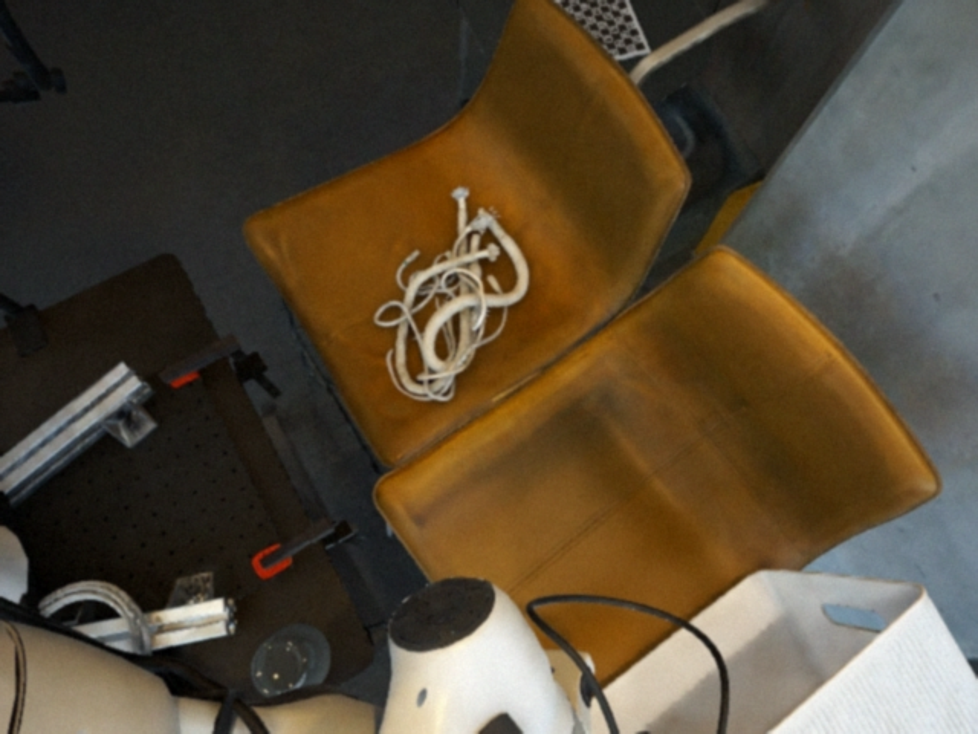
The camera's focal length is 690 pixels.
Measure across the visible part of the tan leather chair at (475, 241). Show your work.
Actual span ≈ 42.7 cm
Opposite edges: (400, 148), (567, 354)
Span in pixels = √((567 - 400)² + (354 - 148)²) = 265 px
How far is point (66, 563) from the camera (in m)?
0.799
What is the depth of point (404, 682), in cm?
39.7
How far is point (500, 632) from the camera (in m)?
0.412
